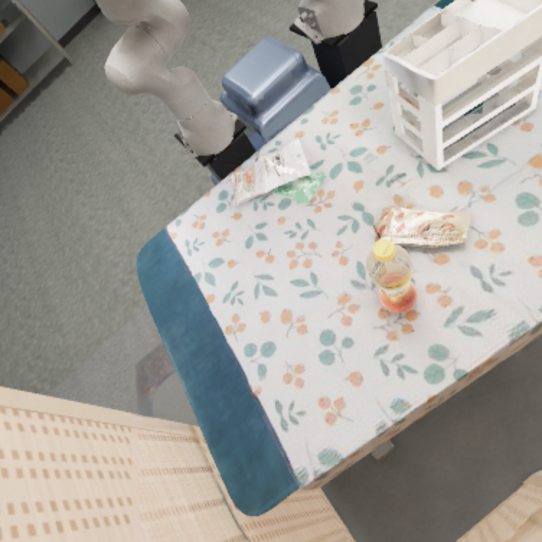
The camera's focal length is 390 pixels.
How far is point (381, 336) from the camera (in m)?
0.736
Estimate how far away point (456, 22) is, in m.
0.685
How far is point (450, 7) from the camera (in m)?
0.721
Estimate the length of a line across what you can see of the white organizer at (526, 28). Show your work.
Actual size ≈ 26.5 cm
Edges: (444, 7), (516, 119)
Size in pixels = √((516 - 444)² + (119 - 7)²) = 133 px
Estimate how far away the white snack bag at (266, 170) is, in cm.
103.3
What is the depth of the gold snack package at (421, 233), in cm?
76.9
